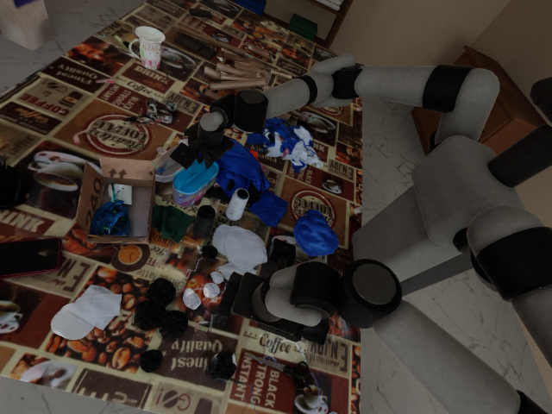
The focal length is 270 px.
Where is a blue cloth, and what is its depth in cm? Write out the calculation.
Pixel: (321, 242)
Edge pixels: (313, 213), (313, 256)
Size in the image = 256 − 213 = 43 px
True size ≈ 13.4 cm
Distance = focal length × true size / size in the image = 270 × 13.4 / 43 = 84.1 cm
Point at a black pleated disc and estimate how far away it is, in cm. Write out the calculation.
Pixel: (222, 372)
Edge pixels: (213, 356), (232, 375)
Size in the image = √((232 − 213)² + (375 − 356)²) = 27 px
True size ≈ 5.5 cm
Distance = focal length × true size / size in the image = 270 × 5.5 / 27 = 55.0 cm
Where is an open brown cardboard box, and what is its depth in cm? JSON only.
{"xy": [142, 172], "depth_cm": 67.6}
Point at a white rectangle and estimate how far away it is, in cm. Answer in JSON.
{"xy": [76, 308], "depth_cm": 53.0}
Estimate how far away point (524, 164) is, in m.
0.43
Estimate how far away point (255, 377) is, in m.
0.57
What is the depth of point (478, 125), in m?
0.53
